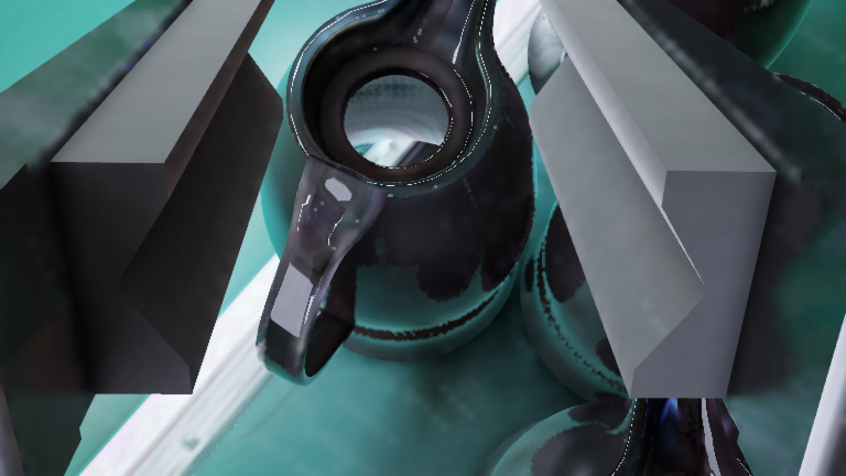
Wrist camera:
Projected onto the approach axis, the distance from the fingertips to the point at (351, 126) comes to 32 centimeters.
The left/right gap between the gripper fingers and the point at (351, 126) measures 3 centimeters left.
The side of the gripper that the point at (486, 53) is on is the right.
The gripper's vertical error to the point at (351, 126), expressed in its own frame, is 13 centimeters down.
